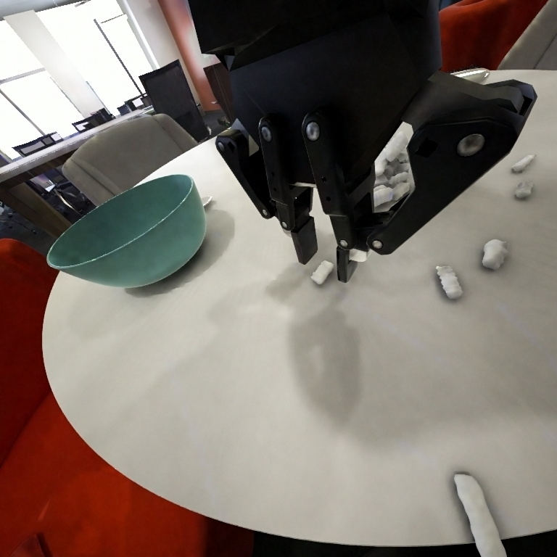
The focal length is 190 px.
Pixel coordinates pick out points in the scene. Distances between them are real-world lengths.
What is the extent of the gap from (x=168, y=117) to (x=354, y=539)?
130.2cm

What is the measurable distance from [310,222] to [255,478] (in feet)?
0.537

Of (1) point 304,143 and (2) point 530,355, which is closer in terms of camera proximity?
(1) point 304,143

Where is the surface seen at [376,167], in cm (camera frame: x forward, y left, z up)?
(22.0, -11.5, 13.1)

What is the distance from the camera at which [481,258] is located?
147mm

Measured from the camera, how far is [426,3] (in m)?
0.046

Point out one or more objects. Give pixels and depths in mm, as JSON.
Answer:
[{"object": "green bowl", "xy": [141, 245], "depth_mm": 169}]

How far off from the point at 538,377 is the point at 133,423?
254mm

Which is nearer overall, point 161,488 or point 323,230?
point 161,488

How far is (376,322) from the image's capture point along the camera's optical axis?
0.452ft

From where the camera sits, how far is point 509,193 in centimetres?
17.9

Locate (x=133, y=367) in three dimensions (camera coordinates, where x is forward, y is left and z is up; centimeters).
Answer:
(16.7, 12.9, -7.9)

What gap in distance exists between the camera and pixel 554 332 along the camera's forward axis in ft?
0.358

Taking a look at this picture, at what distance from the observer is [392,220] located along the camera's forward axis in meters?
0.080

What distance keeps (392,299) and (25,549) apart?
2.442 ft

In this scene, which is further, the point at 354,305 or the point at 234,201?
the point at 234,201

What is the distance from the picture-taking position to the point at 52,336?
0.220m

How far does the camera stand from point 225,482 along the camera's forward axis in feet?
0.346
